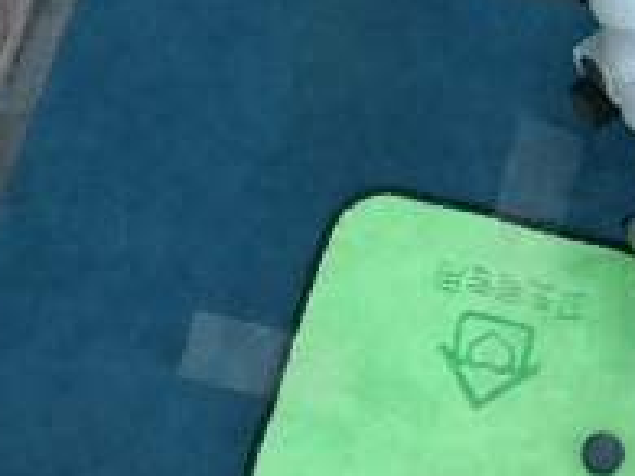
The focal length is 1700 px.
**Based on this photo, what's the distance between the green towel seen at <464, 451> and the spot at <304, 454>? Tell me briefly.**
Somewhere around 0.11 m.

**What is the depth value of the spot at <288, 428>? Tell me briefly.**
The spot at <288, 428> sits about 1.24 m away.

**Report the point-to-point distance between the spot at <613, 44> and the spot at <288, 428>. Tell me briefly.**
~0.38 m

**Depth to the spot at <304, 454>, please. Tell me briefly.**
Estimated at 1.24 m.

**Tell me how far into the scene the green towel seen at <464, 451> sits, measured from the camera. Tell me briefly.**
It's roughly 1.24 m from the lens.

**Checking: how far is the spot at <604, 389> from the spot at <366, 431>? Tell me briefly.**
About 0.17 m, straight-line.

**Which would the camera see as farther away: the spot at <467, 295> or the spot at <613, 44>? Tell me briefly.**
The spot at <467, 295>, by depth.

